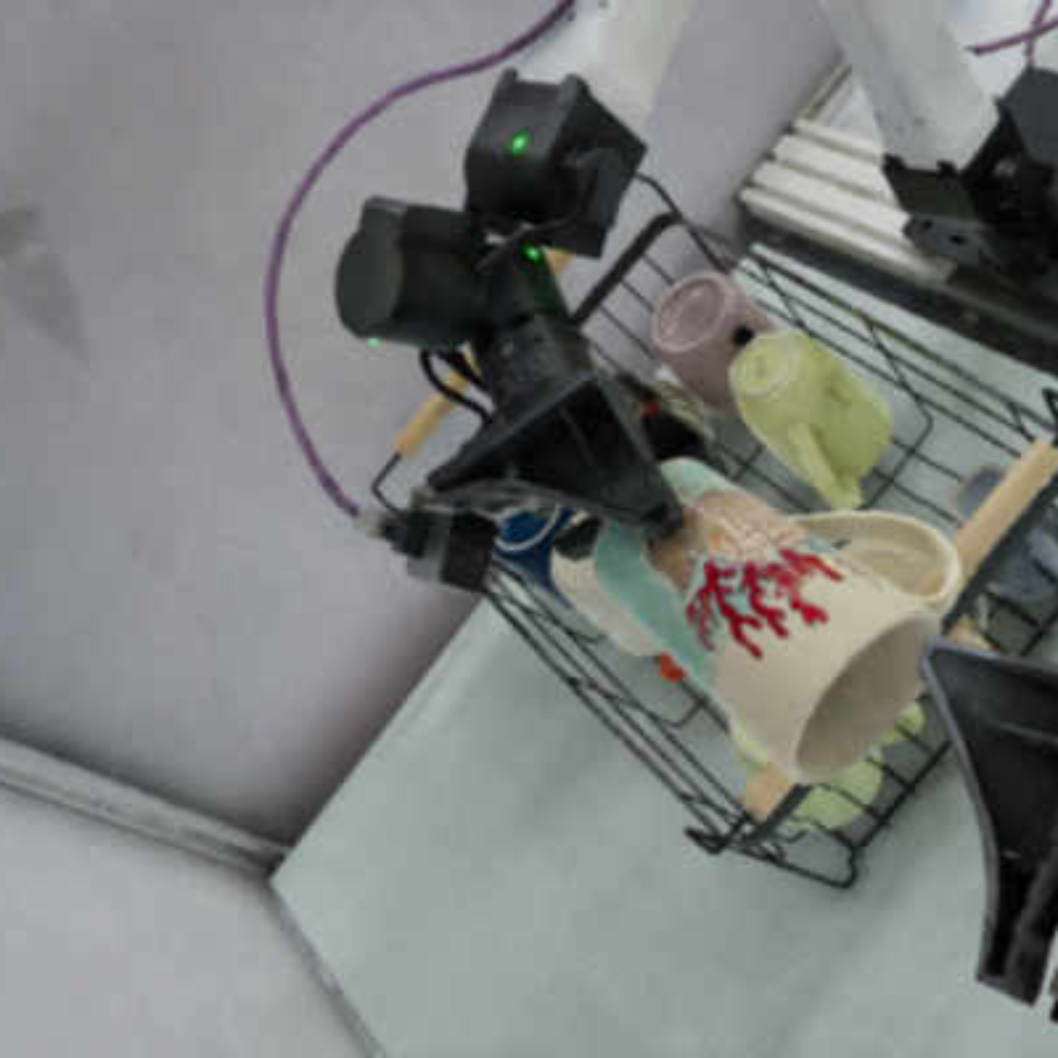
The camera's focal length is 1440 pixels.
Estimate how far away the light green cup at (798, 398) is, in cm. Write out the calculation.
True size: about 12.9 cm
Opposite edges: (743, 350), (874, 465)
Size in the image = sqrt((874 - 743)^2 + (465 - 350)^2) = 174 px
Distance from the camera = focal length * true size / size in the image = 1440 * 12.9 / 174 = 106.8 cm
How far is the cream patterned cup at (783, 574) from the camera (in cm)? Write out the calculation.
True size: about 15.4 cm
Opposite edges: (669, 460), (912, 703)
Size in the image = sqrt((912 - 669)^2 + (703 - 460)^2) = 344 px
Distance from the camera = focal length * true size / size in the image = 1440 * 15.4 / 344 = 64.5 cm
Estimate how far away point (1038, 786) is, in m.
0.45
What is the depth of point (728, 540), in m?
0.62
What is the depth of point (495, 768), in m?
1.16
